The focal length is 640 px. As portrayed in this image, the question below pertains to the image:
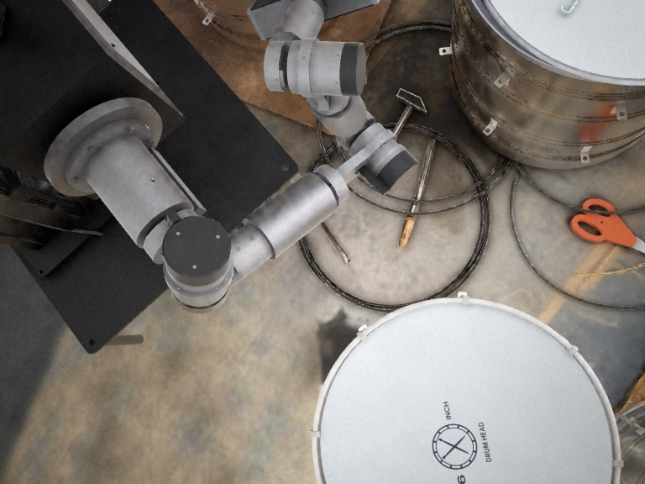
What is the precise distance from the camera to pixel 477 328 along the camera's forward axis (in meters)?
0.91

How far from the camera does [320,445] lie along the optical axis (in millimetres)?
924

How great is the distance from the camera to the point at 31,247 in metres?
1.13

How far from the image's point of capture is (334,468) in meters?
0.92

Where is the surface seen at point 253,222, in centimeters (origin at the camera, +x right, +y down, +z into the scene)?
(-8.9, -2.5, 81.8)

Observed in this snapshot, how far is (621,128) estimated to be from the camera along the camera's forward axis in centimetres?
109.6

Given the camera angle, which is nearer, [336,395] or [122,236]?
[336,395]

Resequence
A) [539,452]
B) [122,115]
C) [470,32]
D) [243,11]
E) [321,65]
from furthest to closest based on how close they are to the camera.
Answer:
[243,11] > [470,32] > [539,452] > [122,115] > [321,65]

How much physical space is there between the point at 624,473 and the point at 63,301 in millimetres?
1011

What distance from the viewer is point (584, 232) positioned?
131.7 centimetres

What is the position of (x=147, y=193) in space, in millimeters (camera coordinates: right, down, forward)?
(-203, -56, 736)

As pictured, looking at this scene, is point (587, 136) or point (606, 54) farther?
point (587, 136)

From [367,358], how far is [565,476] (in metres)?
0.31

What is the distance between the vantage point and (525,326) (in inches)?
35.19

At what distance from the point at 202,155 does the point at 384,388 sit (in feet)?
1.72

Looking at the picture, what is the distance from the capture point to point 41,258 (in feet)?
3.78

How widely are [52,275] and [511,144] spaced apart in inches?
35.84
